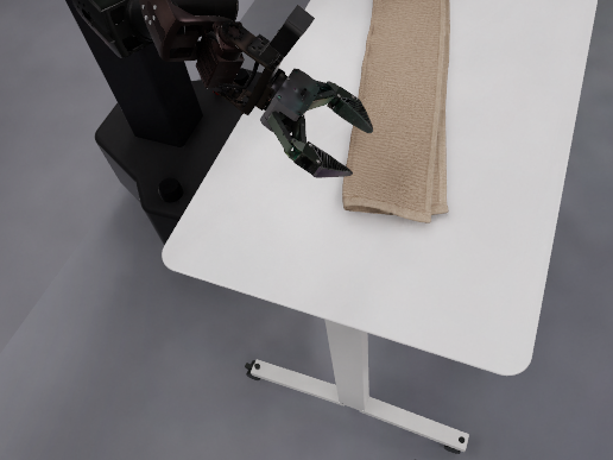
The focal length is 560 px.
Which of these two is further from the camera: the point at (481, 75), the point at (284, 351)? The point at (284, 351)
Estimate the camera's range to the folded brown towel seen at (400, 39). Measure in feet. 3.8 feet
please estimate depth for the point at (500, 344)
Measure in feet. 2.6 feet
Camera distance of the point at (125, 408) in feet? 5.3 feet
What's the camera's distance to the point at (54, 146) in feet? 7.2 feet
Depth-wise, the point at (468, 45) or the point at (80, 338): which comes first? The point at (468, 45)
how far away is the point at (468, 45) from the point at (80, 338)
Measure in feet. 4.5 feet
